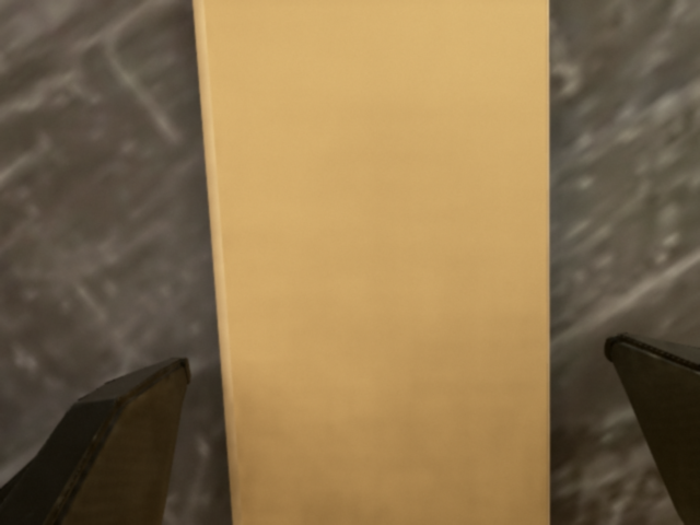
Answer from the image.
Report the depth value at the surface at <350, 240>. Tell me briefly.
I'd estimate 9.9 centimeters.
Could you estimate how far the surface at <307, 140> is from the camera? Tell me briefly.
I'd say 9.7 centimeters.
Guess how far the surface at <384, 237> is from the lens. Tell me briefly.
I'd estimate 9.9 centimeters.
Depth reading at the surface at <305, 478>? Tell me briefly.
Estimated at 10.4 centimeters.
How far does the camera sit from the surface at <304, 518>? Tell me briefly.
It's 10.5 centimeters away.
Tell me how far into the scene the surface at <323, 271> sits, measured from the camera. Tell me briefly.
That's 9.9 centimeters.
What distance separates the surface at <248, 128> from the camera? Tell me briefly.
That's 9.6 centimeters.
